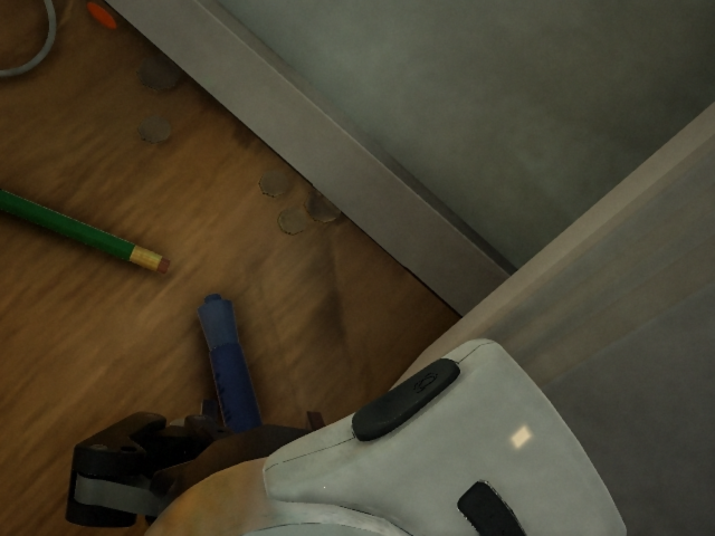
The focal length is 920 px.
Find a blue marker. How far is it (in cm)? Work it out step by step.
Pixel: (231, 383)
Edge pixels: (216, 392), (252, 383)
Apparent size = sqrt((252 - 216)^2 + (392 - 383)^2) = 37 px
True size: about 1.8 cm
Distance = focal length * true size / apparent size = 920 * 1.8 / 37 = 44.8 cm
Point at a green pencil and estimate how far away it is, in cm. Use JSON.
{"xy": [106, 245], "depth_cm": 45.9}
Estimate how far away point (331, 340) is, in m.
0.489
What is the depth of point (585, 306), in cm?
29.6
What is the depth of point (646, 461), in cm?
31.7
